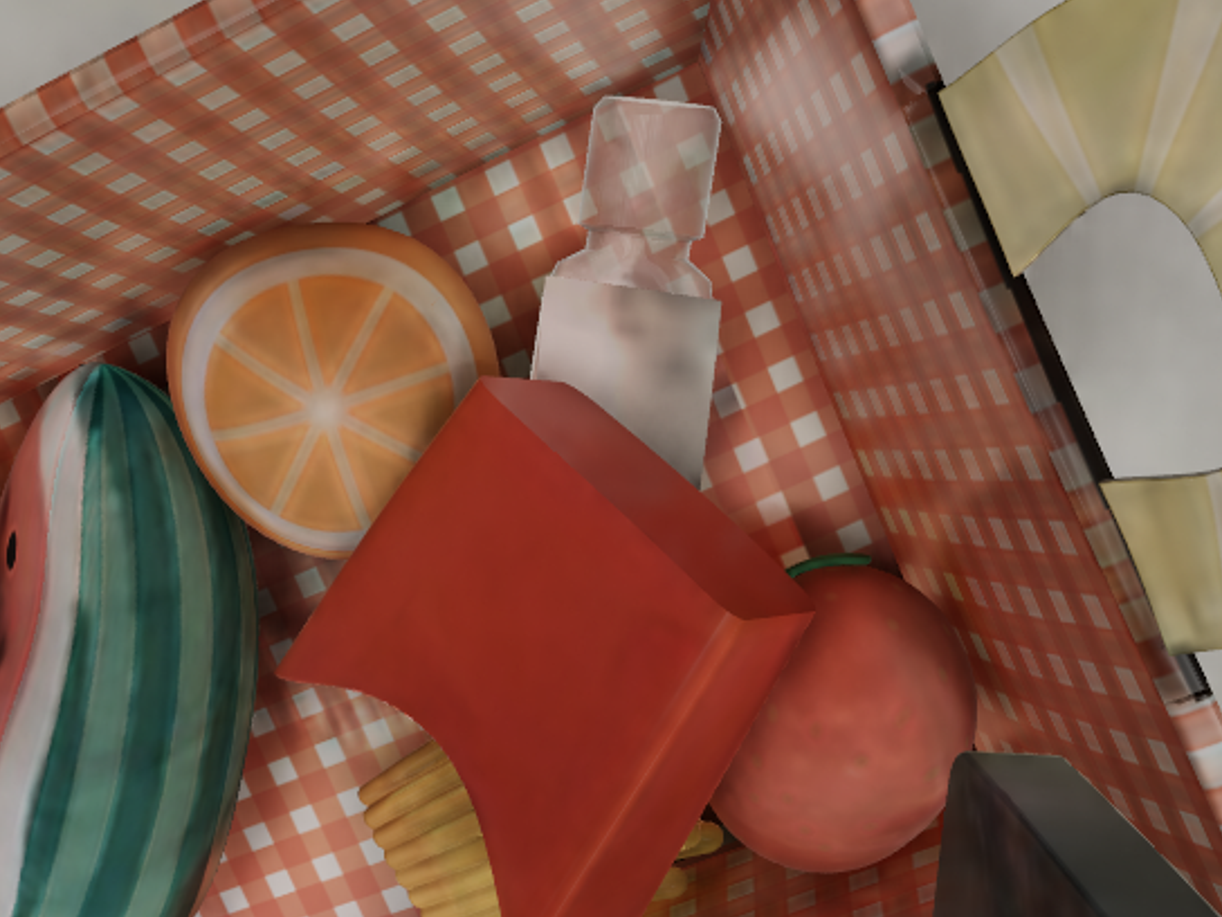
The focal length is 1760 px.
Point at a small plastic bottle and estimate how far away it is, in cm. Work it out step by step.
Pixel: (641, 282)
Endpoints: (546, 279), (716, 299)
Size in the image = sqrt((716 - 546)**2 + (299 - 279)**2) = 171 px
True size ~ 2.8 cm
Distance from the camera = focal length * true size / size in the image = 1760 * 2.8 / 171 = 28.8 cm
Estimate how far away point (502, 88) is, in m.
0.28
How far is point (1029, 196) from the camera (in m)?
0.21
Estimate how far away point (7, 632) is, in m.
0.31
